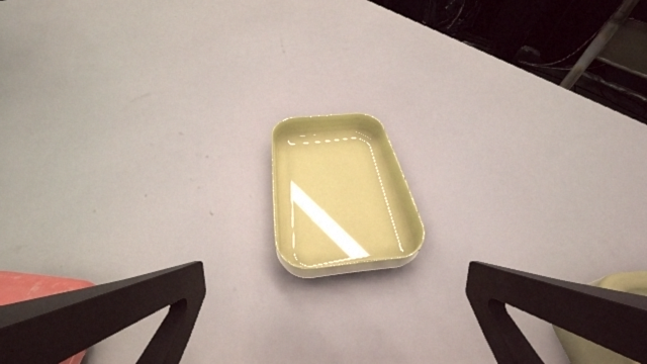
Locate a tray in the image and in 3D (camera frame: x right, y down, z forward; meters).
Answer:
[365, 225], at (0.027, 0.028, 0.182)

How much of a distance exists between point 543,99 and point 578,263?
0.578ft

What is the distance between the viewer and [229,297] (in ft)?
0.508

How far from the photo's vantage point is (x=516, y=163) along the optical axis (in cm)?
22.3

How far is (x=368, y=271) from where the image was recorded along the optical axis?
166mm

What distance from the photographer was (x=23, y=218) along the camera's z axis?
18.2 cm

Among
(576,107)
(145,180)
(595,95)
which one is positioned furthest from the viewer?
(595,95)

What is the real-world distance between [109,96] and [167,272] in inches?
10.08

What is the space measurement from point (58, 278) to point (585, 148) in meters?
0.361

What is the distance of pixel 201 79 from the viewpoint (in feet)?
0.932

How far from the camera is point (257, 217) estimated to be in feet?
0.611

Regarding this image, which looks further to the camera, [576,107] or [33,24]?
[33,24]

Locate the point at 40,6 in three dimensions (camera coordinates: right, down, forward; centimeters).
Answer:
(-37.4, -23.2, 38.0)

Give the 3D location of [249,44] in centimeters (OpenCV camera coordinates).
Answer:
(-8.6, -15.8, 33.0)

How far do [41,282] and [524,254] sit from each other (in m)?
0.253

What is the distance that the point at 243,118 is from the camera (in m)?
0.248

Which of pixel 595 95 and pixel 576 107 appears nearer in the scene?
pixel 576 107

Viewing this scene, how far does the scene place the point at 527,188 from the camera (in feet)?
0.680
